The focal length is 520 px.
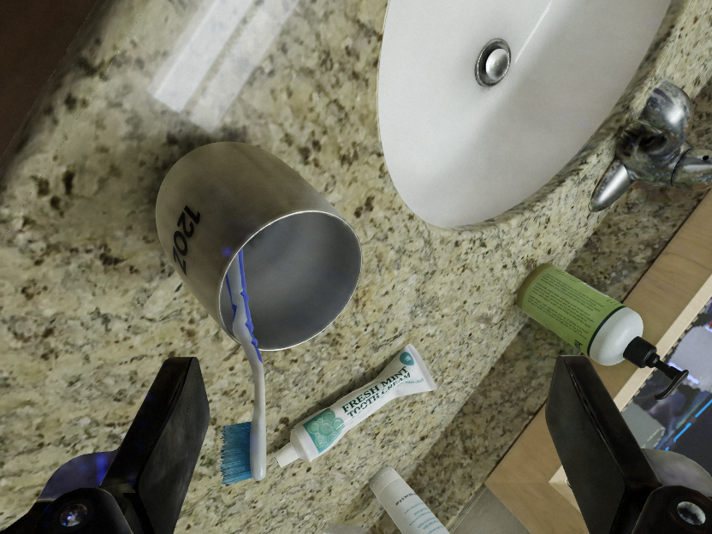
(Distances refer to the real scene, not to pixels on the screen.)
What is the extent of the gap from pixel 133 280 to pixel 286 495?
317mm

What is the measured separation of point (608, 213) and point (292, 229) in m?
0.466

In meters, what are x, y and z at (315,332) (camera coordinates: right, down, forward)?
(-0.021, 0.035, 0.275)

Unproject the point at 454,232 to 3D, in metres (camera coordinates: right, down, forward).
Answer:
(0.093, -0.033, 0.483)

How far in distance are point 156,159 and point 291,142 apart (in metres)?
0.085

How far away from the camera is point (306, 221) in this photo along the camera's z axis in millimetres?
313

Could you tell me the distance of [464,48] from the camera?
1.905 ft

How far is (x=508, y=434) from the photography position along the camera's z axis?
613 mm

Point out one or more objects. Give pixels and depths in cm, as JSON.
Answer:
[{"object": "silver metal cup", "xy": [305, 234], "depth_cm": 31.6}, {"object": "metal tap", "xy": [661, 126], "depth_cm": 45.9}, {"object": "green soap pump bottle", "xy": [605, 326], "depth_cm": 52.0}]

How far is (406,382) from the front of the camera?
507 mm

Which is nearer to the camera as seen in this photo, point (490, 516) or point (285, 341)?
point (285, 341)

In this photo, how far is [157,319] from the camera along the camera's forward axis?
0.345 m

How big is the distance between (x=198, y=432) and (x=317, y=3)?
10.35 inches

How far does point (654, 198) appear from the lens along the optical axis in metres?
0.601

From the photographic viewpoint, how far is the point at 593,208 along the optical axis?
1.938ft

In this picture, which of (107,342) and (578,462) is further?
(107,342)

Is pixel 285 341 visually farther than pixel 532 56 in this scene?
No

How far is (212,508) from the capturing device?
18.70 inches
